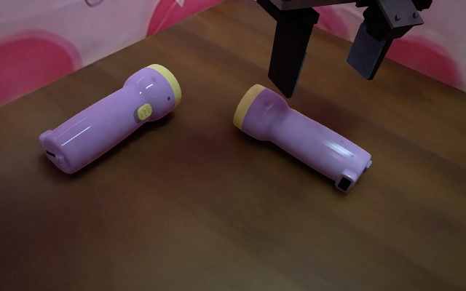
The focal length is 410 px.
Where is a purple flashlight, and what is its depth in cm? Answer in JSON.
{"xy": [287, 129], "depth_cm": 34.5}
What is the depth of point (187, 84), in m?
0.424
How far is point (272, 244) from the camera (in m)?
0.297
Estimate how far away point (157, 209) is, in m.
0.303
